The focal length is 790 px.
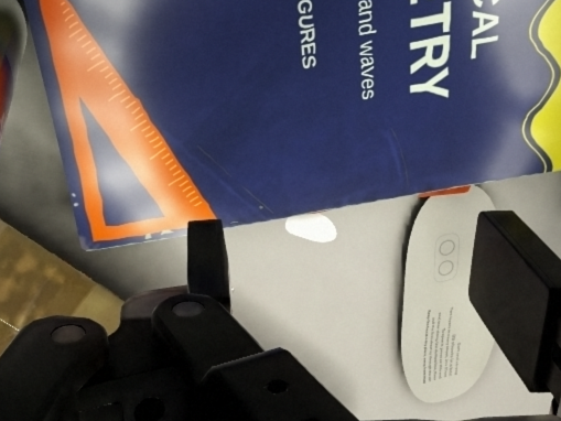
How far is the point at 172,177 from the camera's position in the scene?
0.347m

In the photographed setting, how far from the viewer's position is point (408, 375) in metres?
0.478

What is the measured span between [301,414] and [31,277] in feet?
0.884

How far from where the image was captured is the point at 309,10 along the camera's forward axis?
0.329 metres

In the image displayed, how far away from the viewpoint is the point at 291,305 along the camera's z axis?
44.8 centimetres

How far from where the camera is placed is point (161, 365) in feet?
0.388

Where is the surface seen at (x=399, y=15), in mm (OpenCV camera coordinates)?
(48, -80, 338)

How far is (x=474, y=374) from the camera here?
0.494 meters

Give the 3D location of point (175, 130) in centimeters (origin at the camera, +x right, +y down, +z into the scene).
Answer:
(-4.5, -3.4, 33.8)

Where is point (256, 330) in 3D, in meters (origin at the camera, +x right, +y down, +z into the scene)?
(-0.014, 0.069, 0.451)

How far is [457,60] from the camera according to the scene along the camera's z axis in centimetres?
35.2

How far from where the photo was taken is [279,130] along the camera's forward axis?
1.142ft

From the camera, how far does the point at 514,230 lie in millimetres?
160

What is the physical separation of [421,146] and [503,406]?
23.0 centimetres
